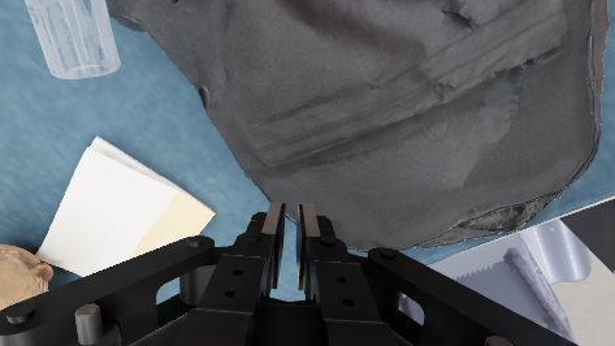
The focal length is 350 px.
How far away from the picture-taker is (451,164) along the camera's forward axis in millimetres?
309

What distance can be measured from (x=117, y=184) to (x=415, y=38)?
12.48 inches

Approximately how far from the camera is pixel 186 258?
9.7 centimetres

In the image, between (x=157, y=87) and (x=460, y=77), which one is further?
(x=157, y=87)

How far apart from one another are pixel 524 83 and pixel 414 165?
0.097m

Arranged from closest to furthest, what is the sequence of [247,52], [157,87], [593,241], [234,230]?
[247,52], [157,87], [234,230], [593,241]

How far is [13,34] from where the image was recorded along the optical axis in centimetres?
29.6

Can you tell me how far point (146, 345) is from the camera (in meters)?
0.065

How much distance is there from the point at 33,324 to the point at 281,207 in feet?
0.313

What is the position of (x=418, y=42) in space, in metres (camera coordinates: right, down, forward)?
(0.076, -0.092, 0.257)

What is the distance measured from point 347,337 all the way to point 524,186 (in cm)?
31.9

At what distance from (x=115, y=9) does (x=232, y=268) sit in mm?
292

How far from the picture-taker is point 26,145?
351 mm

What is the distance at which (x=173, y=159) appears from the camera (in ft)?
1.181

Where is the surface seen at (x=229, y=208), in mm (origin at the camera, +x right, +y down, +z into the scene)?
(-92, 41, 392)

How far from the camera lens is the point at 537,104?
290 mm

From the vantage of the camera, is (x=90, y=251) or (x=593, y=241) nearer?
(x=90, y=251)

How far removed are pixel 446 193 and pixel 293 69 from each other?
0.568 feet

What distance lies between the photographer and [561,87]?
28.6 centimetres

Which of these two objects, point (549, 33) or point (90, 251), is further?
point (90, 251)

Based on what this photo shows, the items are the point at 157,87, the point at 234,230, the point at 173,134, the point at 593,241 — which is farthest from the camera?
the point at 593,241

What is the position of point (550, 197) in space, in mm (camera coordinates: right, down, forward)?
(224, 23, 349)

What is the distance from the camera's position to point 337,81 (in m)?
0.257
